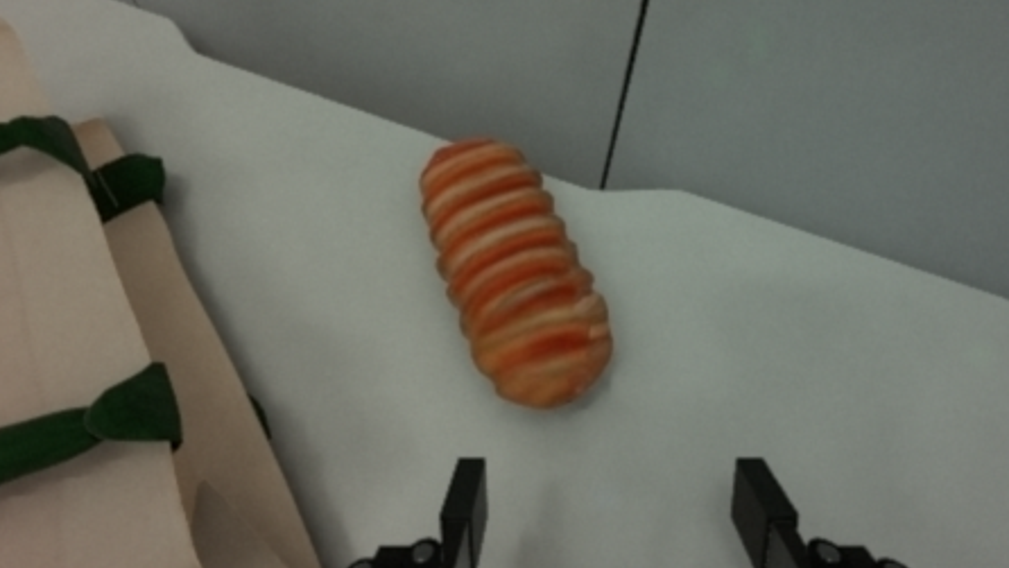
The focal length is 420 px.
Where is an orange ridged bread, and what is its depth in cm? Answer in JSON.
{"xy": [537, 284], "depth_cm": 18.2}
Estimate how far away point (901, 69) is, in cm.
17.7
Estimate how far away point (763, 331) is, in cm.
21.6
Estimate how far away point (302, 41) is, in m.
0.302
